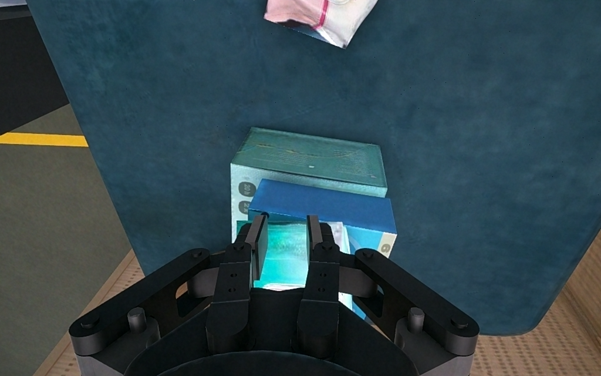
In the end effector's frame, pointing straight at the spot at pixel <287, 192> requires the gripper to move down.
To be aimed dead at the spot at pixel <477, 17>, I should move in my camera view up.
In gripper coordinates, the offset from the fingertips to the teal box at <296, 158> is 0.4 cm right, 0.7 cm up and 16.9 cm forward.
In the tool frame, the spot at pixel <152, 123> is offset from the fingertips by 18.5 cm left, 3.4 cm up and 25.0 cm forward.
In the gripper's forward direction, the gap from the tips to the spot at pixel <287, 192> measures 12.3 cm.
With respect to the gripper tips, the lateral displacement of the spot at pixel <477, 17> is 18.0 cm right.
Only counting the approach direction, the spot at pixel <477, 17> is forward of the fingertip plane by 17.4 cm.
